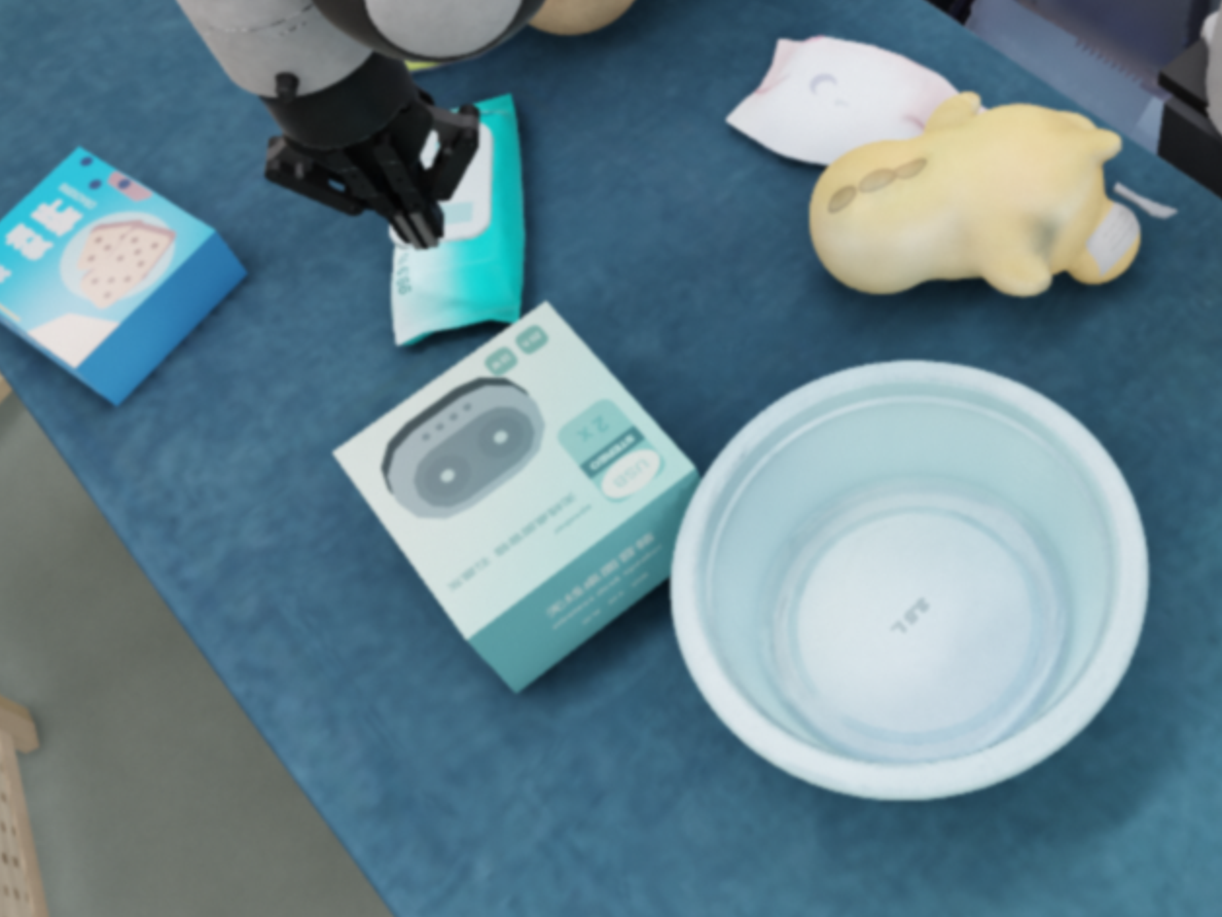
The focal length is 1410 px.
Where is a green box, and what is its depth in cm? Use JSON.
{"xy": [551, 462], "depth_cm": 83.7}
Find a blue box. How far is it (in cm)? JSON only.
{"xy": [78, 259], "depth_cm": 102.8}
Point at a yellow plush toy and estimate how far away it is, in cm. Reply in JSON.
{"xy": [950, 217], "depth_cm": 88.9}
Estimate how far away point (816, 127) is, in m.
1.014
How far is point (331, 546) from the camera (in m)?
0.942
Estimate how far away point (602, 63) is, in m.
1.112
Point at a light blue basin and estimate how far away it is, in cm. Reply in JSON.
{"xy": [905, 563], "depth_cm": 86.7}
